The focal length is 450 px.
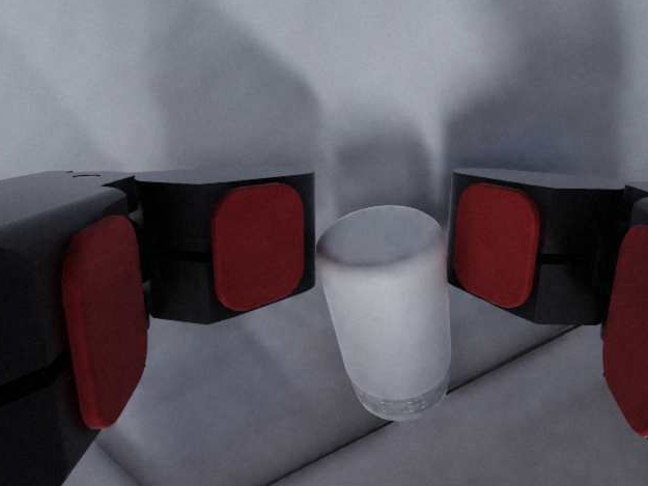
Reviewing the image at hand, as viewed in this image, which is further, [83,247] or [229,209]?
[229,209]

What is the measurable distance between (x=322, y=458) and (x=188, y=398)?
0.072 metres

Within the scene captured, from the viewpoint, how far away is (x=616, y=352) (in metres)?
0.084

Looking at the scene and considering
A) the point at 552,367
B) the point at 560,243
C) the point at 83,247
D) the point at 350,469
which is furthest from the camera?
the point at 350,469

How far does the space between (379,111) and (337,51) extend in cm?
2.7

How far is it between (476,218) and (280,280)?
61 mm

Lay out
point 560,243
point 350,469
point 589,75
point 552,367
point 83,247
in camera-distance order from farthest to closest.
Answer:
1. point 350,469
2. point 552,367
3. point 589,75
4. point 560,243
5. point 83,247

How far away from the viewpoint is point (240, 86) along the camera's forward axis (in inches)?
6.76

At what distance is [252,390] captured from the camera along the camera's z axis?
0.710 feet

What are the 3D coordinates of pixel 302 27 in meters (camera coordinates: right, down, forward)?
(-0.007, -0.079, 0.163)

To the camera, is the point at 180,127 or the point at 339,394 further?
the point at 339,394

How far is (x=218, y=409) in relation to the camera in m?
0.222

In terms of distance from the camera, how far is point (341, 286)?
0.129 meters

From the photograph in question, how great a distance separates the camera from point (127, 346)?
0.086 metres

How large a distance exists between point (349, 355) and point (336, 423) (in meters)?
0.086

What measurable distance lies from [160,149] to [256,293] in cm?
8.9

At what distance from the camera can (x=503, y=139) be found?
6.64 inches

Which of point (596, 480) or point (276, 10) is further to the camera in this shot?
point (276, 10)

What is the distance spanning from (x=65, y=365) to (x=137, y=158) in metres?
0.131

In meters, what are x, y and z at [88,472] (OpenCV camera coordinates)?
(-0.111, 0.109, 0.223)

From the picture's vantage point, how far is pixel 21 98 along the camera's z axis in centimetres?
18.1

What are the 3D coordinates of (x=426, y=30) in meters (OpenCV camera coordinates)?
(0.038, -0.077, 0.159)

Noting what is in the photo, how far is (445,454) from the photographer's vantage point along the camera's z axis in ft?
0.584
